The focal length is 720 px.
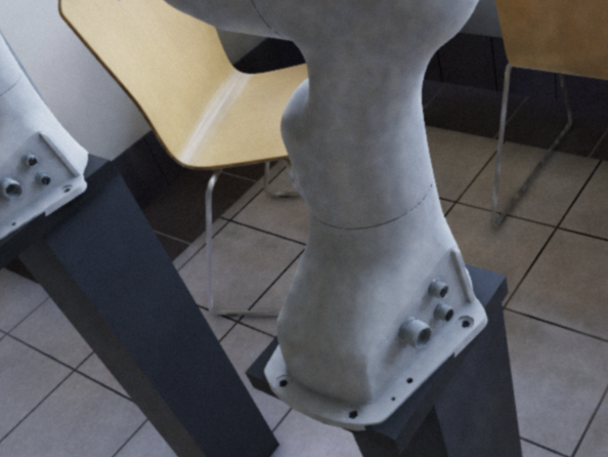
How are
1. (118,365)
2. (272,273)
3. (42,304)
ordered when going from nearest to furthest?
(118,365)
(272,273)
(42,304)

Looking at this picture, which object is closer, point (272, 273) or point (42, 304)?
point (272, 273)

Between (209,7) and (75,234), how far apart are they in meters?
0.611

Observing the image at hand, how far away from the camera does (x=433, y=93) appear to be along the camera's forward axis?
2398 millimetres

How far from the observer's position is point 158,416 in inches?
52.98

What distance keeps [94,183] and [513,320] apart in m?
0.972

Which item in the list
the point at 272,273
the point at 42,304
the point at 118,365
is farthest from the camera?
the point at 42,304

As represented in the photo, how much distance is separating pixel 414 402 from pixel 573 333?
1045 millimetres

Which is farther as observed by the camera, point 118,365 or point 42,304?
point 42,304

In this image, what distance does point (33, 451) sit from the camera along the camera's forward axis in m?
1.714

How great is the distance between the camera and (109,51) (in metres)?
1.499

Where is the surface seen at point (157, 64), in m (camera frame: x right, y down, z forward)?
(-0.302, -0.342, 1.635)

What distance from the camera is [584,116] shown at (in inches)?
81.92

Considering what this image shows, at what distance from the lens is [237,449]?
141.4cm

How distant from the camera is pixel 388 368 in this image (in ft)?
1.975

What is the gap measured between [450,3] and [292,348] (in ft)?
1.054

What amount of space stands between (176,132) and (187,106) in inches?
3.47

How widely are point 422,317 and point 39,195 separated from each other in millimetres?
599

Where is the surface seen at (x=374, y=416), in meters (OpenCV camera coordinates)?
(0.059, 0.159, 0.591)

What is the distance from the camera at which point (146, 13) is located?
64.81 inches

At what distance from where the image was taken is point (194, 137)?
66.03 inches

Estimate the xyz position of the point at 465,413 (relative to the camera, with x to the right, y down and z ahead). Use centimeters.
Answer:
(16.6, 19.1, 71.3)
